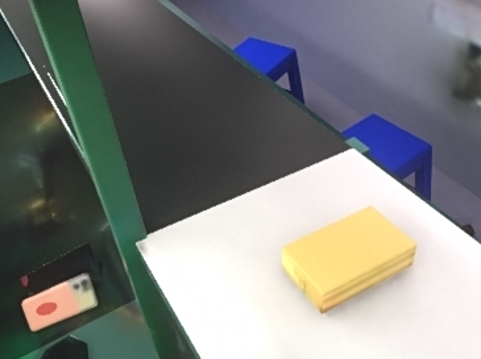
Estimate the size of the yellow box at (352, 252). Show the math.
Physical size ≈ 17.5 cm
Opposite edges: (296, 284), (398, 228)
Size in the image = √((398 − 296)² + (284 − 228)²) = 116 px
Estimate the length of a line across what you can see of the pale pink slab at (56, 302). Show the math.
Physical size ≈ 17.6 cm
Opposite edges: (25, 316), (93, 288)
Size in the image = √((93 − 25)² + (316 − 288)²) = 74 px
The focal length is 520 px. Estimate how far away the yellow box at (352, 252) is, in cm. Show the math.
Depth = focal length × physical size / size in the image = 520 × 17.5 / 116 = 78.4 cm
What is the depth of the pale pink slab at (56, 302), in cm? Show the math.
Depth = focal length × physical size / size in the image = 520 × 17.6 / 74 = 123.7 cm
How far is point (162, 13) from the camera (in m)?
1.61
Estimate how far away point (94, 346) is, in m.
1.24
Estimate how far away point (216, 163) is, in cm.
100.9
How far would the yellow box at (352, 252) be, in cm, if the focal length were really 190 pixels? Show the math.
Depth = focal length × physical size / size in the image = 190 × 17.5 / 116 = 28.7 cm
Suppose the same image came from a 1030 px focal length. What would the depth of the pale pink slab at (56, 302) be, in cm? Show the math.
Depth = focal length × physical size / size in the image = 1030 × 17.6 / 74 = 245.0 cm
